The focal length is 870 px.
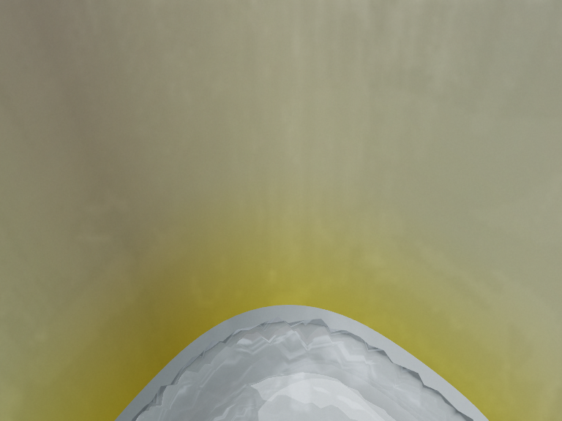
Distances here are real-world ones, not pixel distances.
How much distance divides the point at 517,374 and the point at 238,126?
0.045 m

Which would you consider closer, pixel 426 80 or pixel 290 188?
pixel 426 80

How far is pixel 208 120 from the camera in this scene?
0.084 metres

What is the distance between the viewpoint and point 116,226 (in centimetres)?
8.7

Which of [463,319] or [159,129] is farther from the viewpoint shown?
[463,319]

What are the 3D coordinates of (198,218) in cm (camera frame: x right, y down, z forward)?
(-0.9, 0.1, 9.8)

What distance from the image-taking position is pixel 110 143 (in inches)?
3.02

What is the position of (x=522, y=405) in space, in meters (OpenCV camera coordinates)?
(0.029, 0.024, 0.105)

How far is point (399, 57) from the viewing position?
73 mm

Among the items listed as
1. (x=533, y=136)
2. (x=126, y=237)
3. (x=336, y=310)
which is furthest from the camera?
(x=336, y=310)

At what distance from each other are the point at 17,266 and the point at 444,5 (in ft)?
0.139

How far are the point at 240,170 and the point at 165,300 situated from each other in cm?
2.4

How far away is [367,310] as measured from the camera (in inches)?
4.78

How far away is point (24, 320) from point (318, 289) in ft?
0.163

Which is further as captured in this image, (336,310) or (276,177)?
(336,310)

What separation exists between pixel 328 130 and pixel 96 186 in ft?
0.077

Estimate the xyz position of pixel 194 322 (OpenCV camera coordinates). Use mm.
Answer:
(-12, 16, 121)

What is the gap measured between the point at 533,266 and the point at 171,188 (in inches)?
1.45

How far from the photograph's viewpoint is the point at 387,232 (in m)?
0.099

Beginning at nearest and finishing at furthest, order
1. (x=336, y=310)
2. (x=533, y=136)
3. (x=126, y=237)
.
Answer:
(x=533, y=136) → (x=126, y=237) → (x=336, y=310)

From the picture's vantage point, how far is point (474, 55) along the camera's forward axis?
67mm

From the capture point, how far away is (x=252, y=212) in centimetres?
10.2

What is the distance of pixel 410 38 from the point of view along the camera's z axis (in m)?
0.070
